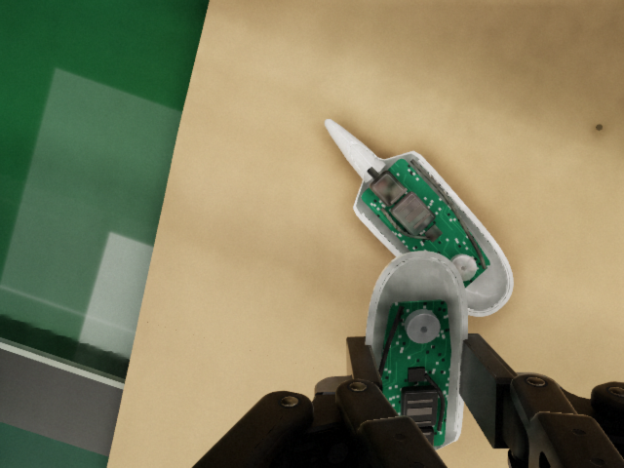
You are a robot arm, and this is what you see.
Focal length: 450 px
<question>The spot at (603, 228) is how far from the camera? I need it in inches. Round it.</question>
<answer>8 in</answer>
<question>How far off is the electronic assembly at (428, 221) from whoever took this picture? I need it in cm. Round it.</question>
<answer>19 cm</answer>
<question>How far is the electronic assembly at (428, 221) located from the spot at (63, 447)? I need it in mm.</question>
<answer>218 mm</answer>
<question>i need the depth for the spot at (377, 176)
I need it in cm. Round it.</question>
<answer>19 cm</answer>
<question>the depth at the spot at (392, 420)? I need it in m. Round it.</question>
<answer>0.10 m</answer>
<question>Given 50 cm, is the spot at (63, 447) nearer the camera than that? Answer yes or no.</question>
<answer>yes</answer>
